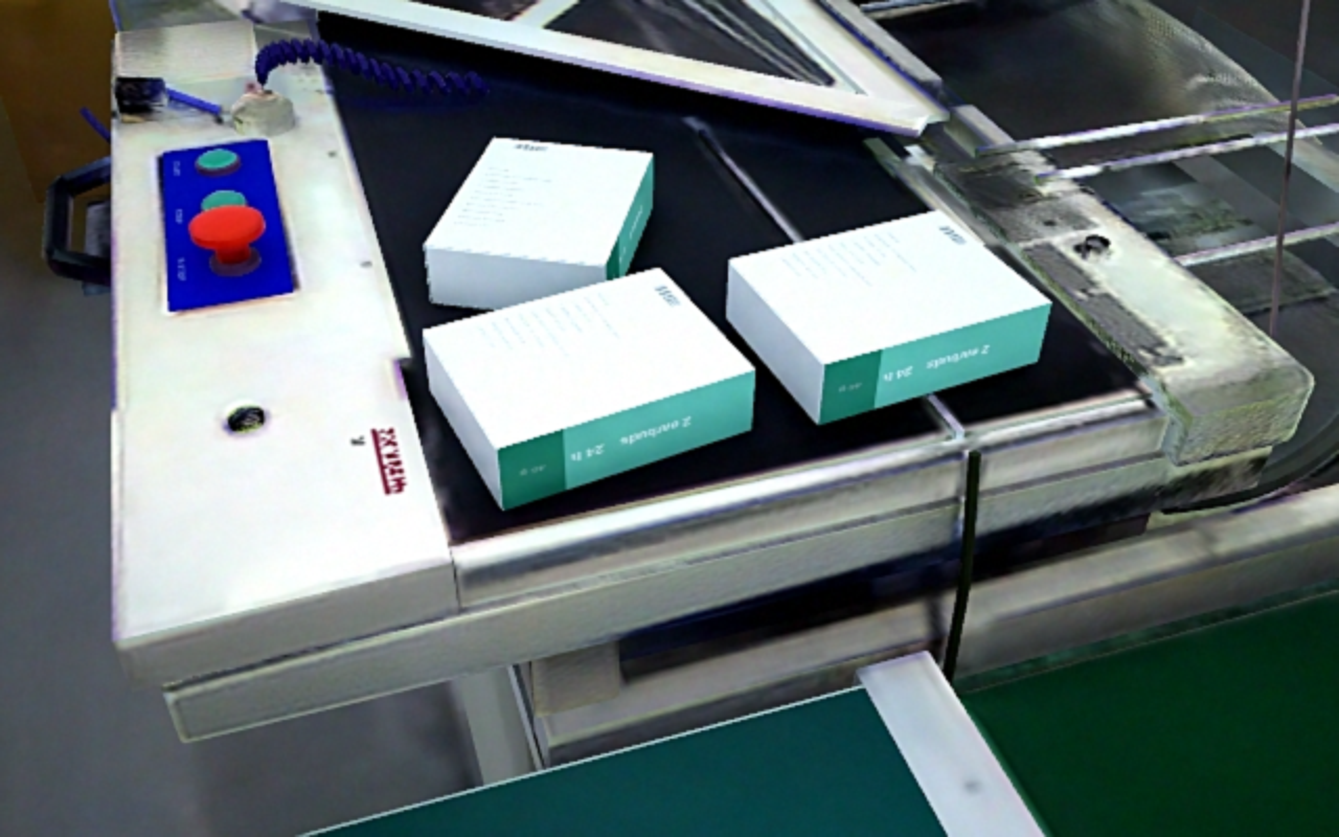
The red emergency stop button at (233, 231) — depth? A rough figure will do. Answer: 27 in
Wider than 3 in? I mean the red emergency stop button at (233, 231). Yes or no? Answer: no
